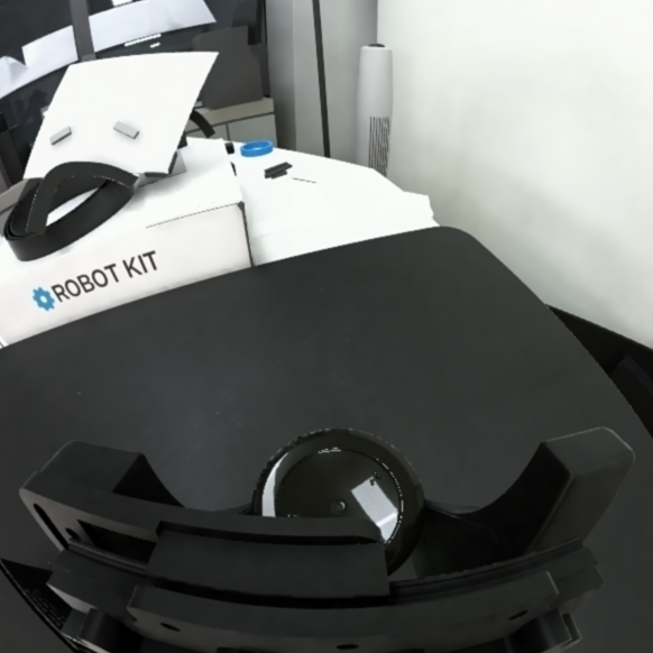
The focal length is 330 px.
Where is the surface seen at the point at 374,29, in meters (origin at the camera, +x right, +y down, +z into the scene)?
(0.248, -1.522, 1.198)

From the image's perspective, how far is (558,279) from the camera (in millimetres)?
1063

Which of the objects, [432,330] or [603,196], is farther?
[603,196]

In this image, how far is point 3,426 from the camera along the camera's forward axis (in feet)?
0.780

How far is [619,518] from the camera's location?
173 millimetres

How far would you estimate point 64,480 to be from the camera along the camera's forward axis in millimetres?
37

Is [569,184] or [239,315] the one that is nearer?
[239,315]

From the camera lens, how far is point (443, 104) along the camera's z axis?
116.6cm

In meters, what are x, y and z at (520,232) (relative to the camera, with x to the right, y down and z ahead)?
(0.790, -0.377, 1.148)

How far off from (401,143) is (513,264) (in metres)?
0.860

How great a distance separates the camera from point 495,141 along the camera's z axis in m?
1.048

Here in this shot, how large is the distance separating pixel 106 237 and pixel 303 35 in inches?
57.98

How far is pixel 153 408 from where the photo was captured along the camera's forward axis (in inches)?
10.63

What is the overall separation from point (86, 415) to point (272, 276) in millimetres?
263

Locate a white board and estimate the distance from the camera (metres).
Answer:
(84,115), 0.305 metres

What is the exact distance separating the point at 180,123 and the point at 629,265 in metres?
1.276

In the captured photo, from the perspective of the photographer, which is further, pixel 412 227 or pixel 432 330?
pixel 412 227

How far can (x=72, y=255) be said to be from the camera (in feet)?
1.011
